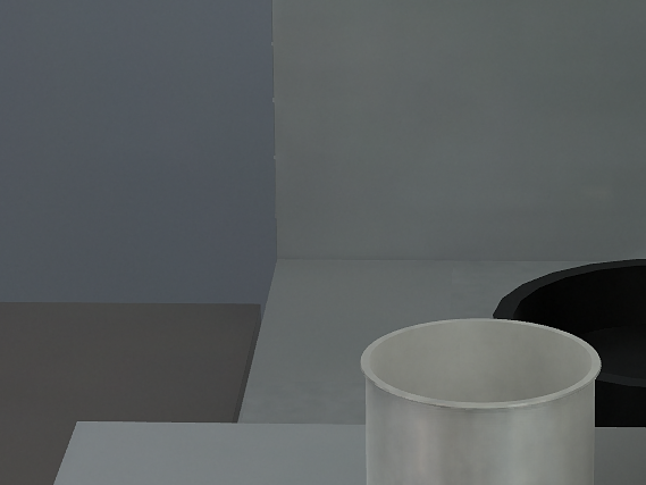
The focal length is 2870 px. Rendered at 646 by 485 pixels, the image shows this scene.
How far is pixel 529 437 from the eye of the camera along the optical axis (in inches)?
47.53

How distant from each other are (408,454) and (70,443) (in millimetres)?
304

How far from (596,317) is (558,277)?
0.063 metres

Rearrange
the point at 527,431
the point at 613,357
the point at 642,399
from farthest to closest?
the point at 613,357
the point at 642,399
the point at 527,431

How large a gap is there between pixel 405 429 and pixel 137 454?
10.85 inches

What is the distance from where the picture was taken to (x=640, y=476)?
1423mm

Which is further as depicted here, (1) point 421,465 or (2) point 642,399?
(2) point 642,399

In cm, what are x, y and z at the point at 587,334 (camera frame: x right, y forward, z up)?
(27.4, 296.8, -9.5)

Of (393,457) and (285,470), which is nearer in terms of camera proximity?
(393,457)

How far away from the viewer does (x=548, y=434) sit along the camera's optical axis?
3.975ft

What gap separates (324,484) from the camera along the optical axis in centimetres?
141.9

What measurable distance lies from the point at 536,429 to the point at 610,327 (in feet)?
5.874

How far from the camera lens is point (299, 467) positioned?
1.440m

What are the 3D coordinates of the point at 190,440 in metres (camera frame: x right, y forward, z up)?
(-0.068, 1.475, -0.102)

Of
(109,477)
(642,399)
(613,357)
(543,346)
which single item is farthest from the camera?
(613,357)

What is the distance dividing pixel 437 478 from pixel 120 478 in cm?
26.3

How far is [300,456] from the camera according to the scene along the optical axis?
1.453 m

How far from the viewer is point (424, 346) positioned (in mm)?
1289

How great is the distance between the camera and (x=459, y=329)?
1.293 meters

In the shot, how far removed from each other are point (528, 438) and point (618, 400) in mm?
1493

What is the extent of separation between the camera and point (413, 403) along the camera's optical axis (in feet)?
3.968

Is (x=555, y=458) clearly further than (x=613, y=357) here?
No

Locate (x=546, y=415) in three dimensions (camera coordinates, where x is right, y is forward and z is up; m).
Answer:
(0.094, 1.208, -0.073)
